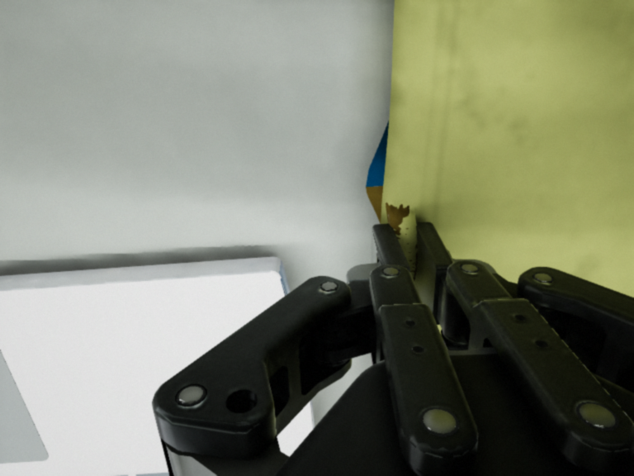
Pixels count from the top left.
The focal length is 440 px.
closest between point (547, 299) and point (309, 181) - point (547, 299)
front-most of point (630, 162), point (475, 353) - point (475, 353)
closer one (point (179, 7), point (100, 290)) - point (179, 7)
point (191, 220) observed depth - 19 cm
